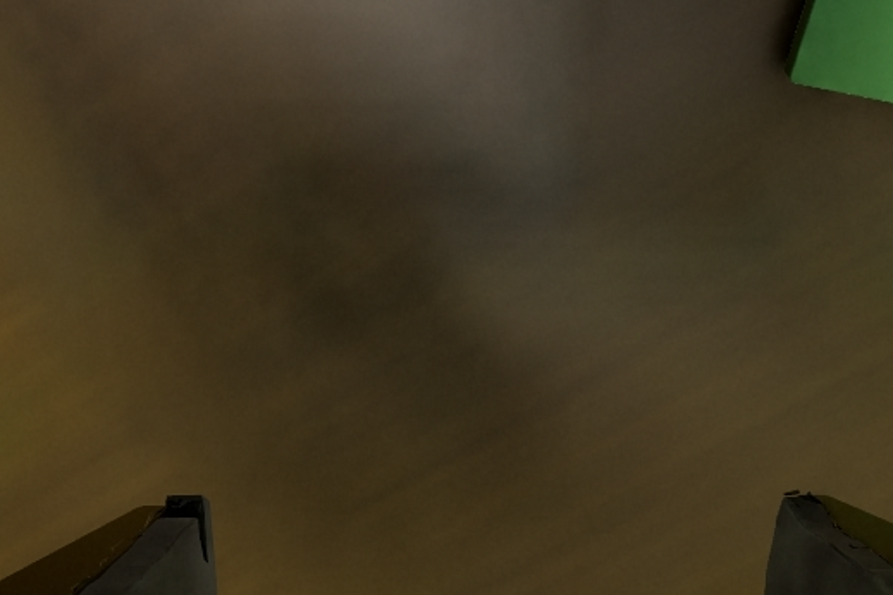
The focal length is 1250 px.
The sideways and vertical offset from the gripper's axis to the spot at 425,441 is 0.006 m left and 0.031 m down.
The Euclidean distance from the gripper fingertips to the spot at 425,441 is 0.073 m.
